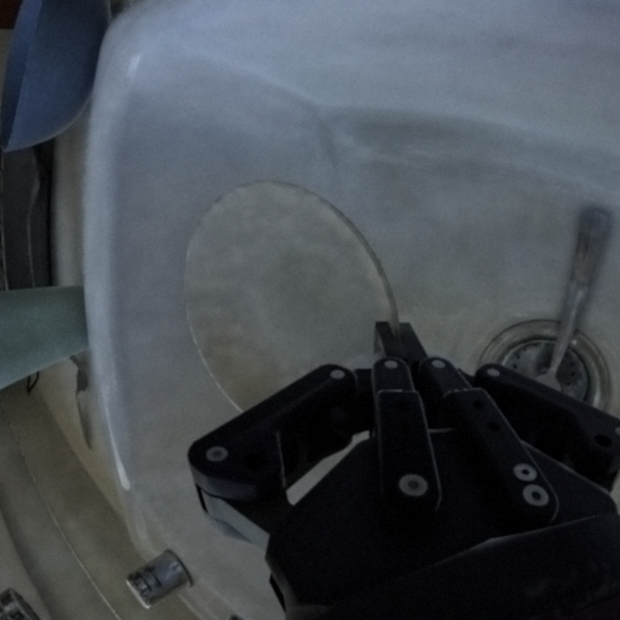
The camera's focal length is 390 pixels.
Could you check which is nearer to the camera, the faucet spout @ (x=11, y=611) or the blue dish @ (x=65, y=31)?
the faucet spout
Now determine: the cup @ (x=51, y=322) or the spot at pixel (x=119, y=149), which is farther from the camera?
the cup @ (x=51, y=322)
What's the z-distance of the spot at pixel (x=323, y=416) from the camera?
approximately 11.9 cm
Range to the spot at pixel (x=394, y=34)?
approximately 13.2 cm
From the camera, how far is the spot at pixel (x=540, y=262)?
approximately 24.5 cm
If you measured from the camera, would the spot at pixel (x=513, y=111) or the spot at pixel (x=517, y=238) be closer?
the spot at pixel (x=513, y=111)
